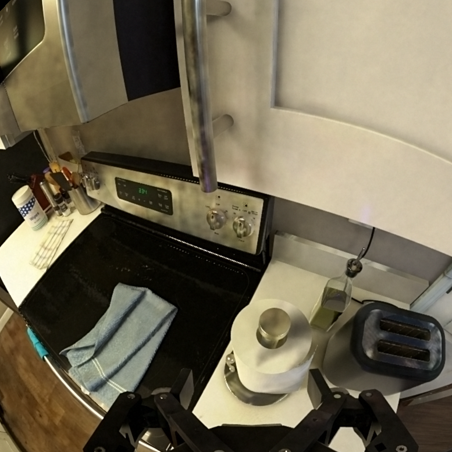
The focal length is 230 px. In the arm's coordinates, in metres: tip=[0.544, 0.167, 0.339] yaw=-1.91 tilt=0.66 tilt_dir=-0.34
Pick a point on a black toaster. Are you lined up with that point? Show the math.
Black toaster: pixel (385, 336)
Spot straight below the gripper: (248, 398)
Offset right in the image ≈ 0.259 m
Offset up in the image ≈ 0.078 m
Image right, in the arm's axes = (cos(yaw), sin(yaw)) = (cos(-1.91), sin(-1.91)) = (-0.333, -0.943)
Image up, in the arm's axes = (-sin(yaw), cos(yaw)) = (0.943, -0.333)
Move = offset right · image right + offset up · image up = 0.259 · (-0.333, -0.943) + 0.078 · (0.943, -0.333) = (-0.013, -0.270) m
Target = tip + move = (0.544, 0.167) + (-0.013, -0.270) = (0.531, -0.103) m
Length of the move = √((-0.013)² + (-0.270)²) = 0.270 m
Lined up (within 0.02 m)? 0.270 ≥ 0.02, so no
